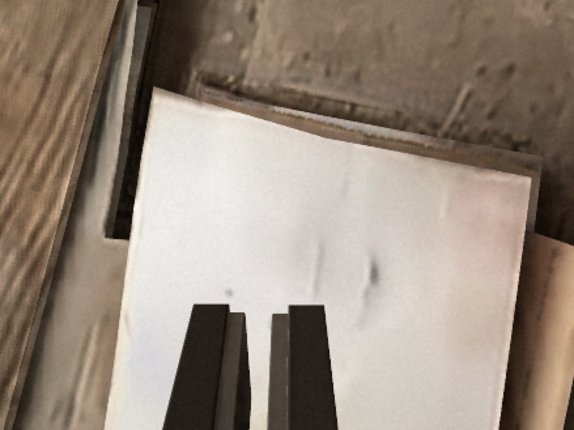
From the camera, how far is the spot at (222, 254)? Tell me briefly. It's 22.3 centimeters away.
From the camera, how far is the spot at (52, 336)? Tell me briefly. It's 23.3 centimeters away.
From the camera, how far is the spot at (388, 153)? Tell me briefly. It's 20.8 centimeters away.
